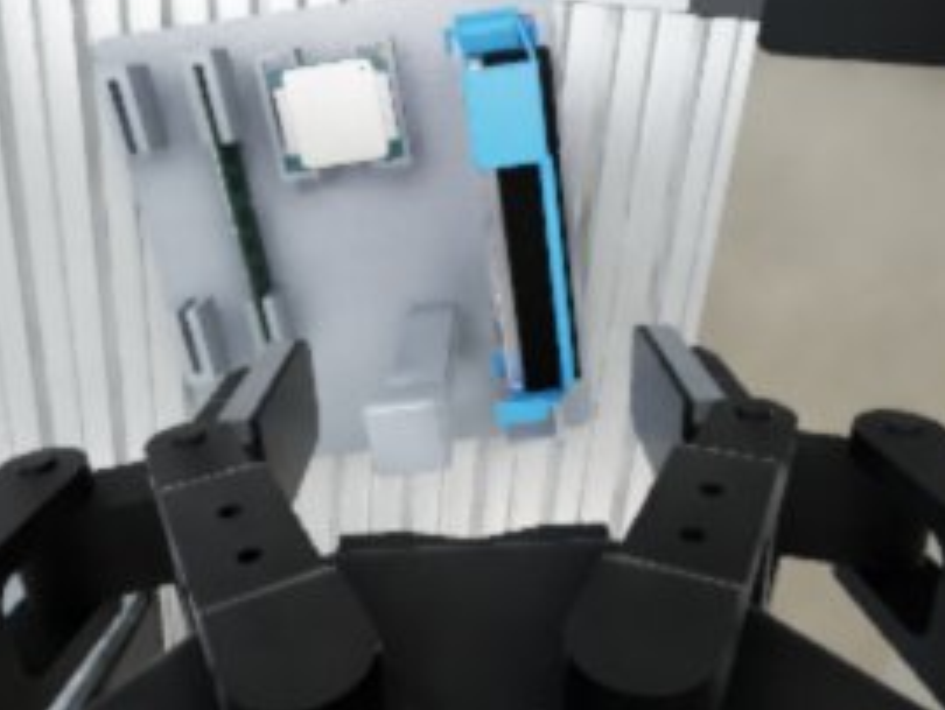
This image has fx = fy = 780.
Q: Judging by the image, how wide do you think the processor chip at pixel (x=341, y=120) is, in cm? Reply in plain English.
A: The breadth of the processor chip at pixel (x=341, y=120) is about 5.2 cm.
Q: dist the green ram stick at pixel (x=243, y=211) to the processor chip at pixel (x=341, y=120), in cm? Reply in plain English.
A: The Euclidean distance from the green ram stick at pixel (x=243, y=211) to the processor chip at pixel (x=341, y=120) measures 6.3 cm.
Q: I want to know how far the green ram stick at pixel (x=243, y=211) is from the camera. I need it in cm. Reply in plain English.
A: Along the camera's viewing axis, the green ram stick at pixel (x=243, y=211) is 36.2 cm out.
